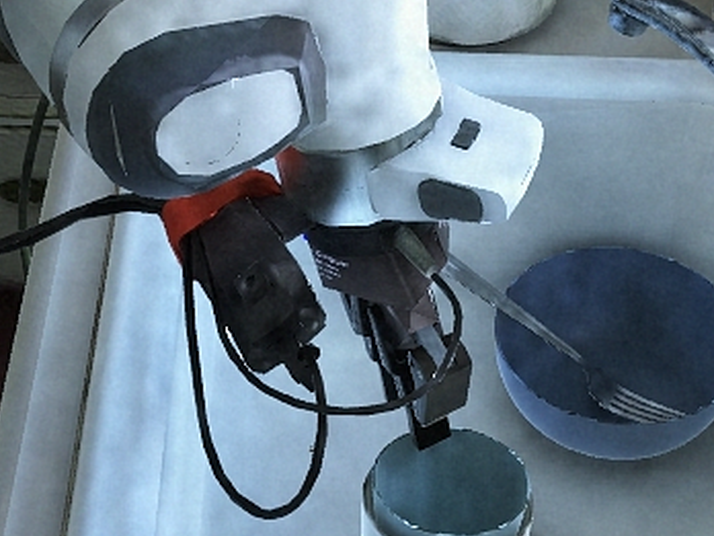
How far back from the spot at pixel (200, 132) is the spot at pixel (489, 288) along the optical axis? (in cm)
45.6 cm
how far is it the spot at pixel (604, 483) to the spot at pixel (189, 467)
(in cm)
30.0 cm
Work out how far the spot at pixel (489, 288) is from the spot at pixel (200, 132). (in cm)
48.8 cm
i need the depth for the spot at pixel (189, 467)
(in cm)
106.8 cm
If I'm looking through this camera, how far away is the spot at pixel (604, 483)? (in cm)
120.2 cm
